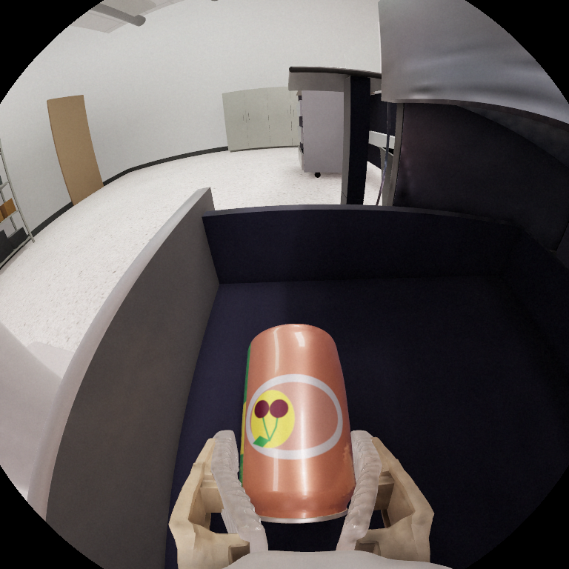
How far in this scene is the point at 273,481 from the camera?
79 millimetres

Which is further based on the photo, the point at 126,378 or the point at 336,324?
the point at 336,324

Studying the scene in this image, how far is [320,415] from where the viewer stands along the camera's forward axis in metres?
0.104

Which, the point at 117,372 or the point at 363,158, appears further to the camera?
the point at 363,158

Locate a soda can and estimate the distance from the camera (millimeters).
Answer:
[284, 372], 121 millimeters

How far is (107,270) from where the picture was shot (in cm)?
101.8

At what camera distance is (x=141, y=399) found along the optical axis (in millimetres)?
118

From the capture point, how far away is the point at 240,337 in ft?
0.786

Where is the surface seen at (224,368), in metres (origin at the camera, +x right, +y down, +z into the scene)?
(-0.058, 0.082, 0.211)

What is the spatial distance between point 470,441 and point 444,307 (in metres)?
0.173

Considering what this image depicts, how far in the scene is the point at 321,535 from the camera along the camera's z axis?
93mm

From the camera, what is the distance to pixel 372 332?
0.235 meters

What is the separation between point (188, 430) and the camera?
16.1 cm

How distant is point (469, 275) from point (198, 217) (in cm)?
40.3

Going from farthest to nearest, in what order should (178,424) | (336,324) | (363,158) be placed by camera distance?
(363,158), (336,324), (178,424)

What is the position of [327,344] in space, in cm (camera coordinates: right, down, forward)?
(2.7, 3.8, 14.3)

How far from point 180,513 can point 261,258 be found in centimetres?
26.1

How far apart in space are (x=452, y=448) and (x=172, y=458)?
0.235m
